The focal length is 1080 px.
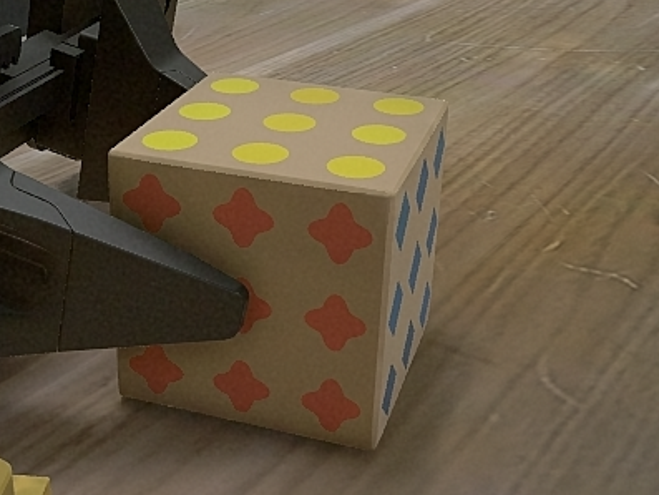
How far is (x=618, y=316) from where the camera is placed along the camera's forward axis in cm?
27.0

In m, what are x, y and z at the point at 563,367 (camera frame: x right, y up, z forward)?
(0.053, -0.027, 0.248)

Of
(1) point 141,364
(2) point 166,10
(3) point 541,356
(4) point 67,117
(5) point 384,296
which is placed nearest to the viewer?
(5) point 384,296

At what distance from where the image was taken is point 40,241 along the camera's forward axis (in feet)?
0.654

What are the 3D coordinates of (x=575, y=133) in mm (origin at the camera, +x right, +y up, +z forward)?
(87, 40, 387)

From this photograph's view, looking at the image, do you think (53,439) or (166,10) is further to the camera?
(166,10)

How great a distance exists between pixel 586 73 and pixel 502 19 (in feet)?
0.294

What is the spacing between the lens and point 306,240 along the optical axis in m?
0.200

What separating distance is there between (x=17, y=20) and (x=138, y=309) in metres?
0.512

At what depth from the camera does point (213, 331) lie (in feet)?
0.685

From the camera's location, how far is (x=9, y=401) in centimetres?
22.8

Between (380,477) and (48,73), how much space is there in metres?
0.136

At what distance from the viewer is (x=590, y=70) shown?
45.7 centimetres

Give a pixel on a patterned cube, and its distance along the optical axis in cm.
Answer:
(302, 168), 20.0 cm

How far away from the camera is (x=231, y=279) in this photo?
207 millimetres

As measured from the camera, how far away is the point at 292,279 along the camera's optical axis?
204 mm

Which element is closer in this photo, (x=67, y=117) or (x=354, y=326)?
(x=354, y=326)

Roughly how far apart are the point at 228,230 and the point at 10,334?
48mm
